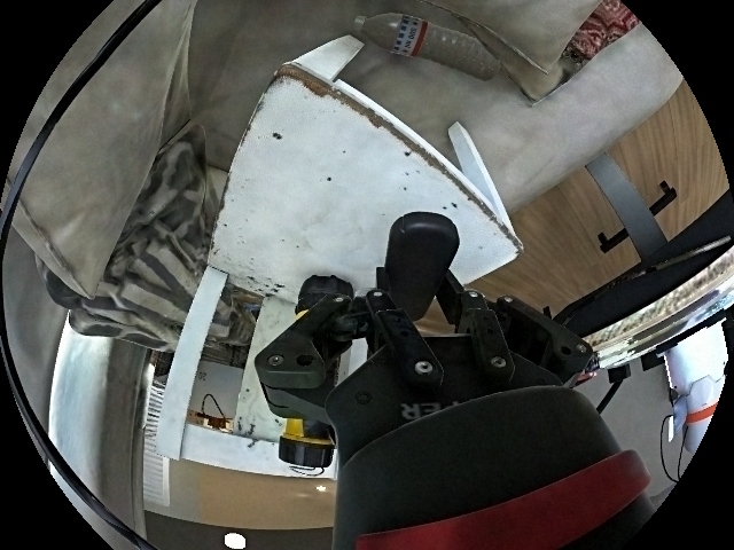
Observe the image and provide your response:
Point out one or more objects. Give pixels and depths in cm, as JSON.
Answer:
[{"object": "dark grey remote", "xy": [419, 254], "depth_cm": 13.8}, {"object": "water bottle", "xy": [395, 31], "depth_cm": 22.2}]

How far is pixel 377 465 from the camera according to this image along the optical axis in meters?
0.037

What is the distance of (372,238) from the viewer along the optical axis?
9.08 inches

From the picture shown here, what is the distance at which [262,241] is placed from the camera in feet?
0.793

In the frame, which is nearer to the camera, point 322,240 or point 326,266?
point 322,240

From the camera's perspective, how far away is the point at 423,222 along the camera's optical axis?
0.398 feet

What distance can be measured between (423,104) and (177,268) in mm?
489

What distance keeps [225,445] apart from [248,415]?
4.9 cm

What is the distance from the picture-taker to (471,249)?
232 millimetres

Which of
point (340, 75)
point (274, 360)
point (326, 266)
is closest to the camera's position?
point (274, 360)

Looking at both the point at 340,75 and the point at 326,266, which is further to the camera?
the point at 340,75

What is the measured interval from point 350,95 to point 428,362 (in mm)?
146

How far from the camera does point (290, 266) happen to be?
277mm

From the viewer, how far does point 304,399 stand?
7.4cm

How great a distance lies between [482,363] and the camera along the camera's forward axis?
7.3 cm

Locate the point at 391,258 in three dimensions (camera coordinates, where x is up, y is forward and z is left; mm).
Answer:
(9, 143, -14)

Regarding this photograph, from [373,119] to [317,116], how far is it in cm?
3.5

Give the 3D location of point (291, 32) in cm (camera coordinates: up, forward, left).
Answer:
(37.4, 25.9, 11.6)
